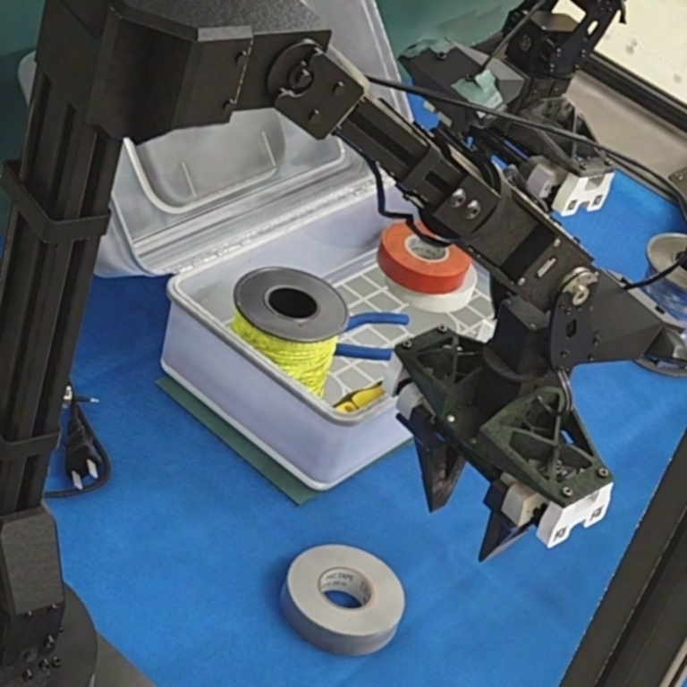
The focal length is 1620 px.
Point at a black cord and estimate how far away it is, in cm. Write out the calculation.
Position in the image: (76, 443)
Endpoints: (65, 451), (110, 464)
Apparent size = sqrt((110 - 65)^2 + (464 - 451)^2) = 47 px
Real size ≈ 3.1 cm
Distance = focal length * real size / apparent size = 1620 * 3.1 / 47 = 106.9 cm
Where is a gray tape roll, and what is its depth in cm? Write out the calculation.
Position in the image: (318, 576)
Endpoints: (285, 581), (399, 619)
Apparent size = sqrt((399 - 285)^2 + (619 - 581)^2) = 120 px
Real size ≈ 7.4 cm
Distance = focal length * real size / apparent size = 1620 * 7.4 / 120 = 99.9 cm
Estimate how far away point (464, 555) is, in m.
1.080
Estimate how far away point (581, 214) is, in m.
1.462
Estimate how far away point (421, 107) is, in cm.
154.4
